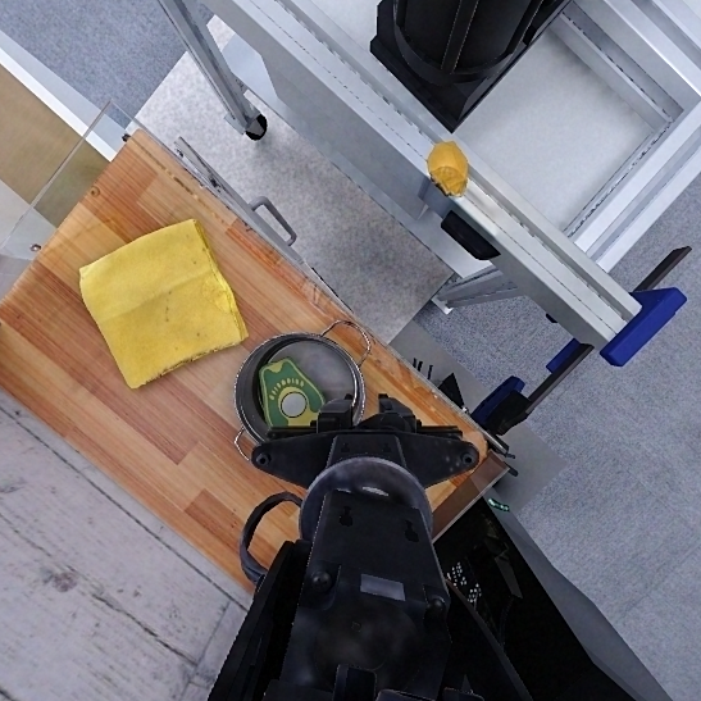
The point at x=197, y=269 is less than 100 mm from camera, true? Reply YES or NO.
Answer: NO
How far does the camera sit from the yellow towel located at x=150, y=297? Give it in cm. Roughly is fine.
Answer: 25 cm
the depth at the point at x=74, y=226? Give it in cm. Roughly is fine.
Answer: 25 cm
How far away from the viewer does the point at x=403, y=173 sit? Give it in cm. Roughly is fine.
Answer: 25 cm
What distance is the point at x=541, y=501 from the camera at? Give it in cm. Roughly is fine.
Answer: 79 cm
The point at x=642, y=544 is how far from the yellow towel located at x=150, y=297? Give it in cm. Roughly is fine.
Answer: 127 cm
